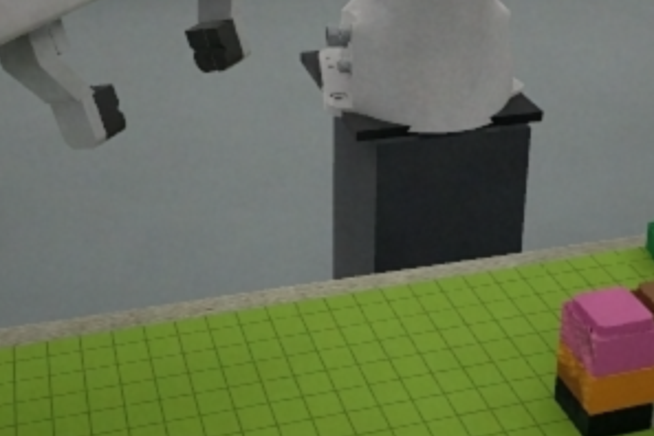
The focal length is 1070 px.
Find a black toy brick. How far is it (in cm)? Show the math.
Position in the image: (582, 421)
Edges: (559, 404), (642, 429)
Size in pixels = sqrt((642 - 559)**2 + (429 - 404)**2) = 87 px
Physical size ~ 3.7 cm
Depth = focal length * physical size / size in pixels = 1070 * 3.7 / 87 = 45.5 cm
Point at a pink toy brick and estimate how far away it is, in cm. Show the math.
Position in the image: (626, 331)
Edges: (602, 288), (619, 373)
Size in pixels = sqrt((619 - 602)**2 + (373 - 288)**2) = 87 px
Physical size ~ 3.7 cm
Depth = focal length * physical size / size in pixels = 1070 * 3.7 / 87 = 45.5 cm
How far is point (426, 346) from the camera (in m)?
0.53
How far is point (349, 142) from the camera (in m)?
0.98
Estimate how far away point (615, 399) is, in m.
0.47
